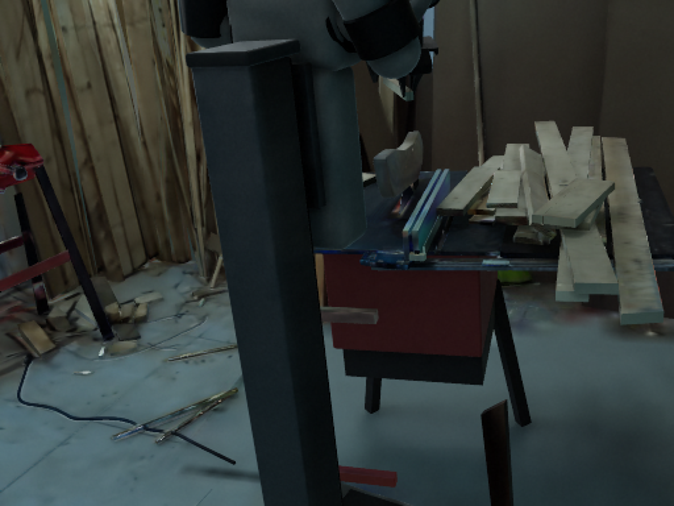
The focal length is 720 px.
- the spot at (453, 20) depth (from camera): 3.01 m.
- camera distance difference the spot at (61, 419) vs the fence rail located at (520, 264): 1.07 m.
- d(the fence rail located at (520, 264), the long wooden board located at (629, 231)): 0.22 m.
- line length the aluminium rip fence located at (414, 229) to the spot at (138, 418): 1.43 m.
